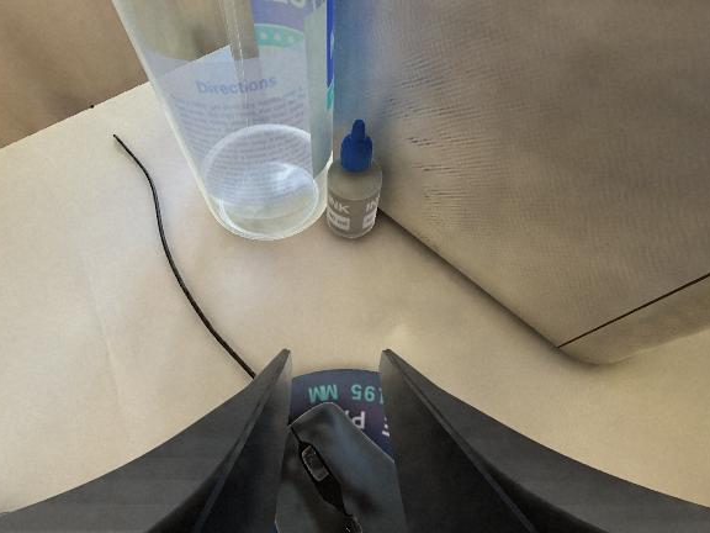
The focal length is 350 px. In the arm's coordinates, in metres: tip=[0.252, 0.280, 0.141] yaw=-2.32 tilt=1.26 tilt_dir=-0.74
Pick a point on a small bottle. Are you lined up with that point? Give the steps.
Small bottle: pixel (355, 198)
Where the gripper would land if lowered straight down: (333, 398)
Gap right in the image ≈ 0.015 m
Gap up in the image ≈ 0.112 m
Image right, in the arm's axes = (cos(yaw), sin(yaw)) = (cos(-2.32), sin(-2.32)) = (-0.681, -0.732)
Image up, in the arm's axes = (-sin(yaw), cos(yaw)) = (0.732, -0.681)
Move = gap right × image right + gap up × image up = 0.015 × (-0.681, -0.732) + 0.112 × (0.732, -0.681) = (0.072, -0.087) m
Goal = tip + move = (0.252, 0.280) + (0.072, -0.087) = (0.324, 0.193) m
Distance to move = √(0.072² + (-0.087)²) = 0.113 m
Lined up (within 0.02 m)? 0.113 ≥ 0.02, so no
